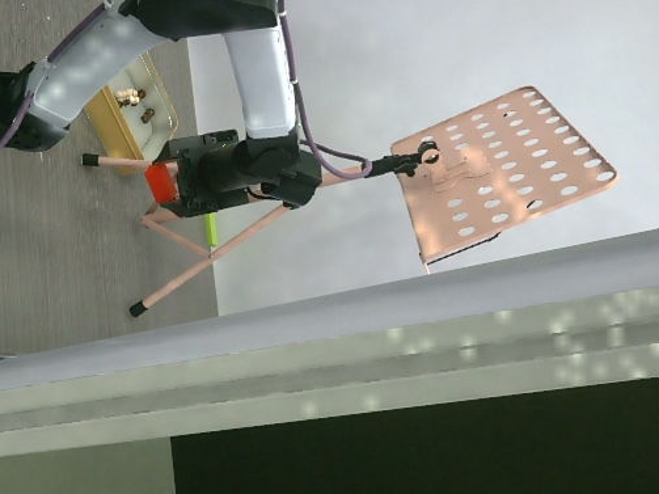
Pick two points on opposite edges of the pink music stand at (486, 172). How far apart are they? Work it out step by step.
True size ≈ 25.4 cm
Opposite edges: (407, 210), (577, 129)
Size in the image = √((577 - 407)² + (210 - 129)²) = 188 px
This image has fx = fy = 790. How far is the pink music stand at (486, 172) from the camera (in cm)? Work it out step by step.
Distance from the camera = focal length × true size / size in the image = 790 × 25.4 / 188 = 106.7 cm
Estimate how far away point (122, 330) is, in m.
1.207
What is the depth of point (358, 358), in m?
0.408
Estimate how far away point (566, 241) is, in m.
1.363
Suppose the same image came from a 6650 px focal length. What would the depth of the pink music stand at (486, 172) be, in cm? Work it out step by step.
Distance from the camera = focal length × true size / size in the image = 6650 × 25.4 / 188 = 898.5 cm
